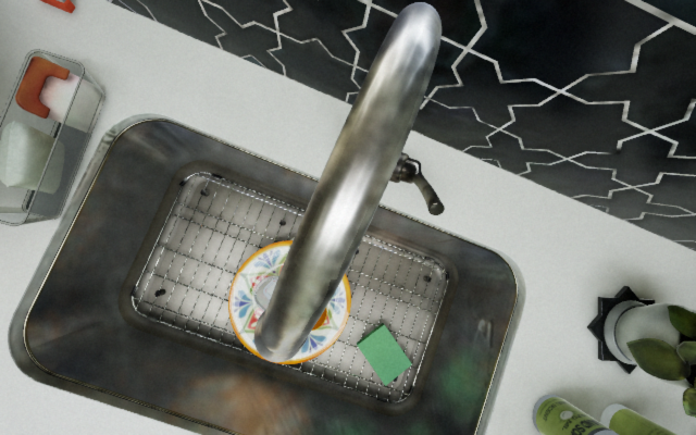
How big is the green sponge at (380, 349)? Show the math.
True span ~ 11.5 cm
Opposite edges: (369, 332), (398, 375)
Span in pixels = sqrt((398 - 369)**2 + (375 - 332)**2) = 52 px
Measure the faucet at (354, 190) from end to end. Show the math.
True span ~ 18.3 cm
Opposite edges: (277, 361), (436, 10)
Span in pixels = sqrt((436 - 277)**2 + (361 - 10)**2) = 385 px
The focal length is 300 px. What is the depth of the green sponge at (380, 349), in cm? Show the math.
Depth = focal length * true span / span in pixels = 300 * 11.5 / 52 = 66.3 cm
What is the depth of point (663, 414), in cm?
52.1
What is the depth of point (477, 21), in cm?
26.6
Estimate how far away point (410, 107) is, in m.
0.11
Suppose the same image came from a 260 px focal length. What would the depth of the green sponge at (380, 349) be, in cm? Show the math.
Depth = focal length * true span / span in pixels = 260 * 11.5 / 52 = 57.5 cm
